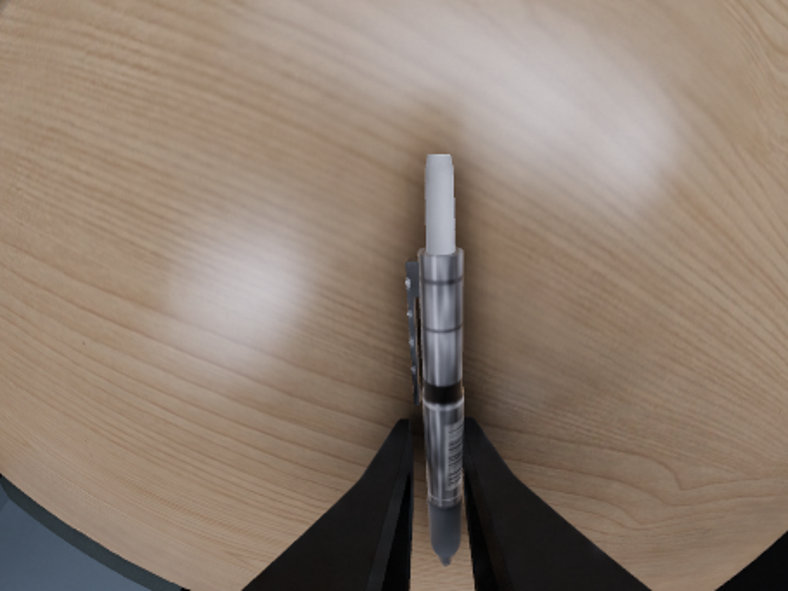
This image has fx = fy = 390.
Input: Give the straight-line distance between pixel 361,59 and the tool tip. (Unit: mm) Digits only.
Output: 97
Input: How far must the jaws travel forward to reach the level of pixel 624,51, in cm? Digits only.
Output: 0.5
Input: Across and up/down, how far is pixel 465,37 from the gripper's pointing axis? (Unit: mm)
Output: right by 6, up by 100
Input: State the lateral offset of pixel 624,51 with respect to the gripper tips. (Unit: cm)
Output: right by 4.2
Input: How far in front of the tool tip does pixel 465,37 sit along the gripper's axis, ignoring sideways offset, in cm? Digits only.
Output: 0.5
